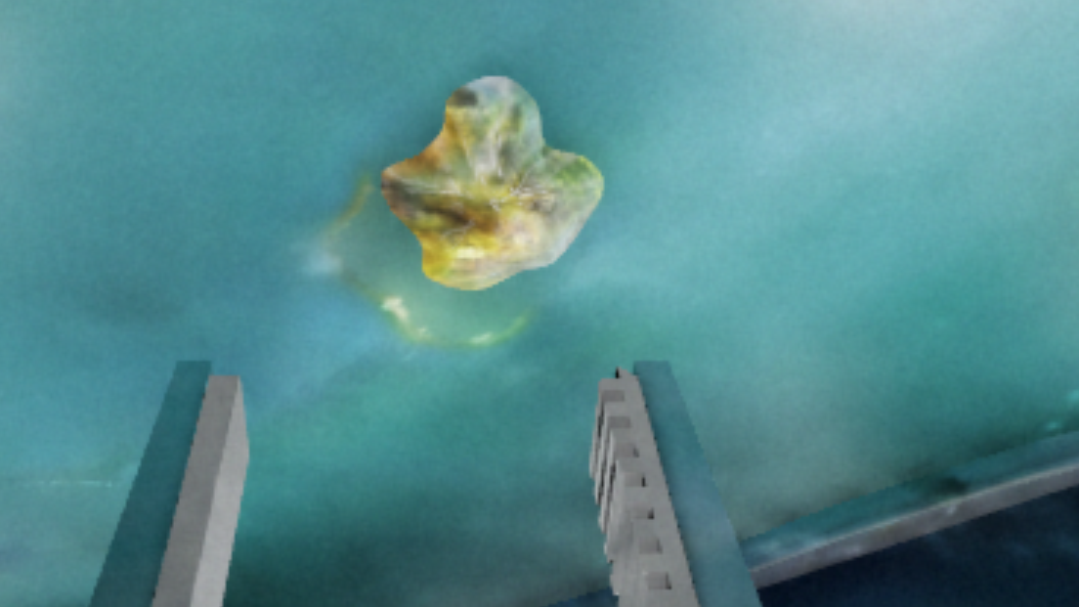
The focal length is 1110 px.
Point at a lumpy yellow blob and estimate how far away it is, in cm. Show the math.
Pixel: (450, 192)
Endpoints: (422, 251), (542, 140)
Span in the image = √((542 - 422)² + (251 - 140)²) = 163 px
Physical span ≈ 1.9 cm
Distance from the camera = focal length · physical span / span in the image = 1110 · 1.9 / 163 = 12.9 cm
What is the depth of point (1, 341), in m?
0.137
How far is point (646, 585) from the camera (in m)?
0.092
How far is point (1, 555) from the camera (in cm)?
16.1
